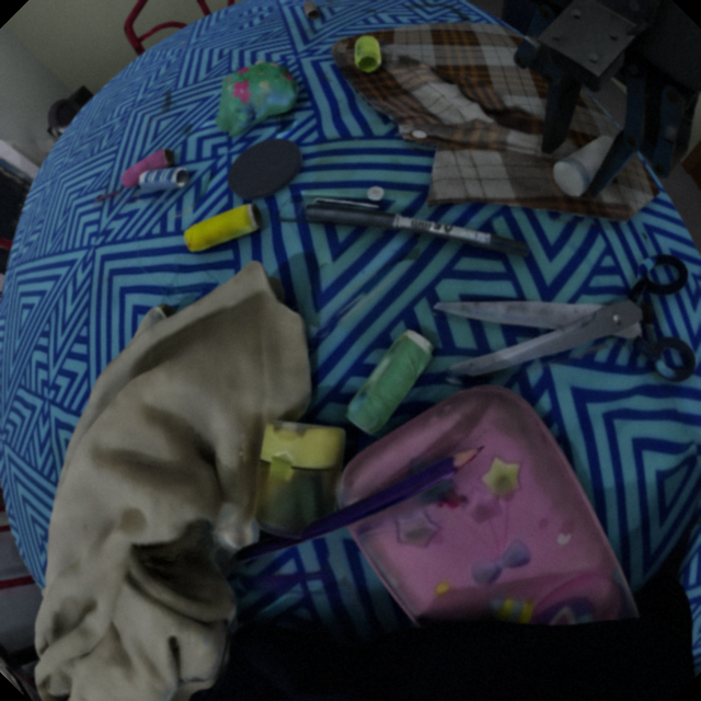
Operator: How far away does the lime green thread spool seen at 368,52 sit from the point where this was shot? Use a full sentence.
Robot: From where the picture was taken, the lime green thread spool seen at 368,52 is about 0.204 meters away.
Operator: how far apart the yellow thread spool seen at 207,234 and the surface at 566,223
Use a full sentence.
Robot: A straight line from the yellow thread spool seen at 207,234 to the surface at 566,223 would be 0.253 meters long.
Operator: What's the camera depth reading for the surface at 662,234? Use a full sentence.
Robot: Looking through the camera, the surface at 662,234 is about 0.165 meters away.
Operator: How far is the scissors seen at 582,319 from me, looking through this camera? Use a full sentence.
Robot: The distance between the lens and the scissors seen at 582,319 is 0.164 meters.
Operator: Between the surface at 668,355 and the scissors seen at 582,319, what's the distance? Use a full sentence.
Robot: Taking depth into account, the surface at 668,355 and the scissors seen at 582,319 are 0.084 meters apart.
